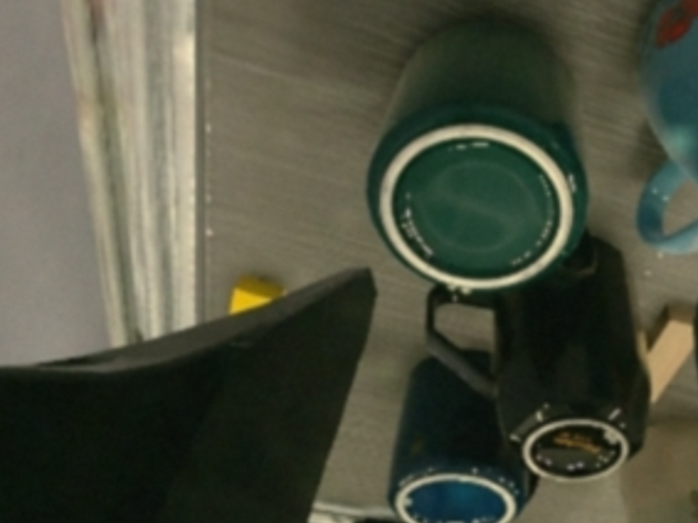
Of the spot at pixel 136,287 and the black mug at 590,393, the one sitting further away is the spot at pixel 136,287.
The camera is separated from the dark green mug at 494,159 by 0.186 metres.
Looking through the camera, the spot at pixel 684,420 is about 0.352 metres away.
